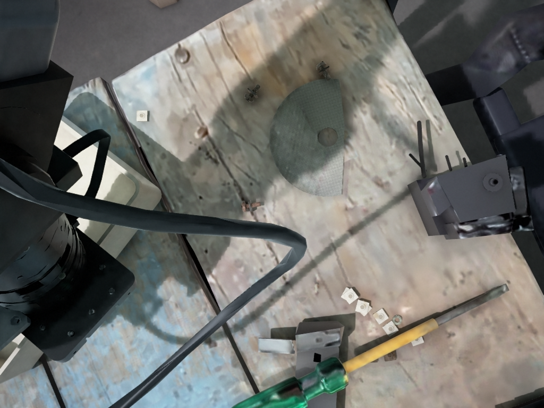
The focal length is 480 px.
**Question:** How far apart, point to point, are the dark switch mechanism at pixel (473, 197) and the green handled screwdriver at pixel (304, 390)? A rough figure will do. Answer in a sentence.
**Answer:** Between the dark switch mechanism at pixel (473, 197) and the green handled screwdriver at pixel (304, 390), the distance is 18 cm.

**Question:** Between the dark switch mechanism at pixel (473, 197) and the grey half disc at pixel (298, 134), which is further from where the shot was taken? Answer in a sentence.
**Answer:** From the camera's viewpoint, the farther of the grey half disc at pixel (298, 134) and the dark switch mechanism at pixel (473, 197) is the grey half disc.

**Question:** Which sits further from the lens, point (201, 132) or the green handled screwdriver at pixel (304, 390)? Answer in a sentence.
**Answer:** Of the pair the green handled screwdriver at pixel (304, 390) and point (201, 132), the one farther out is point (201, 132).

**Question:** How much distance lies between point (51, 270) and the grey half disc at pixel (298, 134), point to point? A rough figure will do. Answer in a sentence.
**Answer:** Measured point to point, point (51, 270) and the grey half disc at pixel (298, 134) are 23 cm apart.

